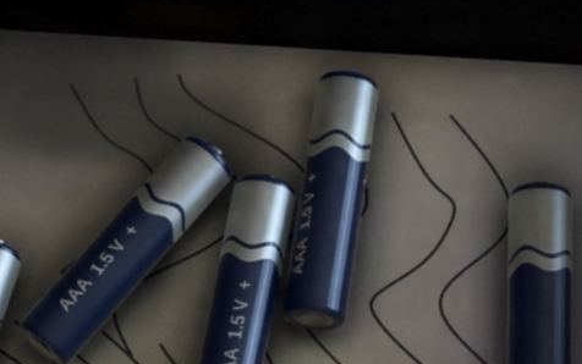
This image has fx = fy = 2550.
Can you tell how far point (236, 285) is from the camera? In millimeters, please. 409
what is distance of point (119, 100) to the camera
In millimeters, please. 434
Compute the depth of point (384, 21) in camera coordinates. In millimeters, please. 431
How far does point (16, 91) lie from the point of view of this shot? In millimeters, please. 436
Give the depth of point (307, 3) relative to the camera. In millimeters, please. 429
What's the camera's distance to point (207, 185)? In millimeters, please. 418
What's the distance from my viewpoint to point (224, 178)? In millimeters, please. 421
